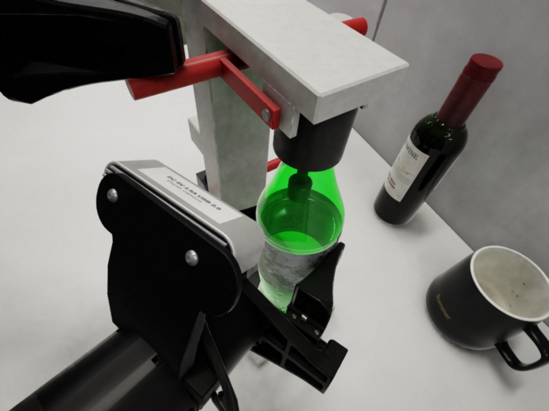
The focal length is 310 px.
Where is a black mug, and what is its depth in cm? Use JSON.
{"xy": [488, 279], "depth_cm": 38.8}
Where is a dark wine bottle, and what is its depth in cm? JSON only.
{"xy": [428, 159], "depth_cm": 36.0}
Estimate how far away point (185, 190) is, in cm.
12.8
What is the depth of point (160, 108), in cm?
59.3
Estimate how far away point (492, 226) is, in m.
0.409
